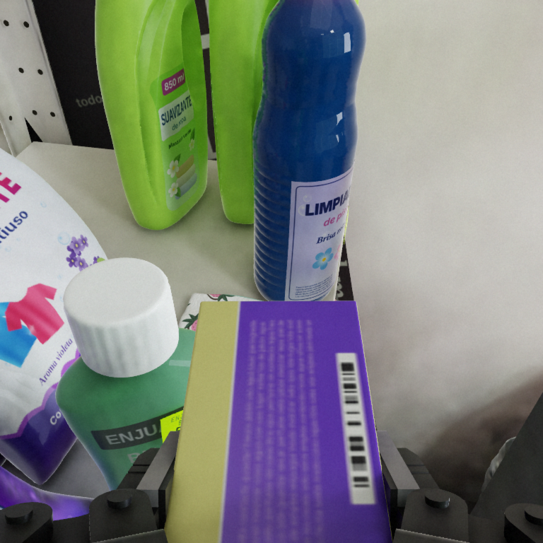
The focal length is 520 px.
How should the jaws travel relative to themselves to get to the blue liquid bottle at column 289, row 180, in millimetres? 10 right; 102 up; 222 forward
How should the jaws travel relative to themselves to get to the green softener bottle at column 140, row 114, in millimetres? 116 left; 166 up; 314 forward
